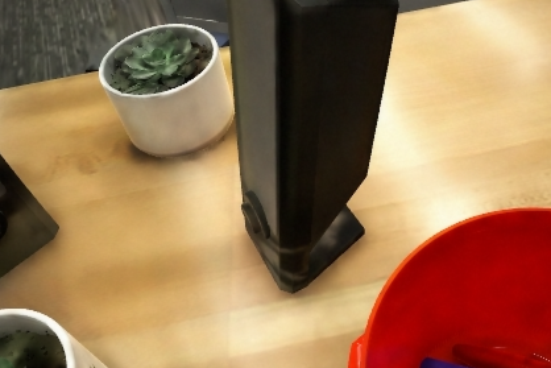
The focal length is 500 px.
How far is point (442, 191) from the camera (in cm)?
31.2
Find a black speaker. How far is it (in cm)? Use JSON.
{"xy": [286, 135], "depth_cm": 19.3}
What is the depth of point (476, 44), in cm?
40.0
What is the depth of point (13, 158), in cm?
36.9
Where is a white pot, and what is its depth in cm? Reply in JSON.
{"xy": [140, 83], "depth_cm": 31.7}
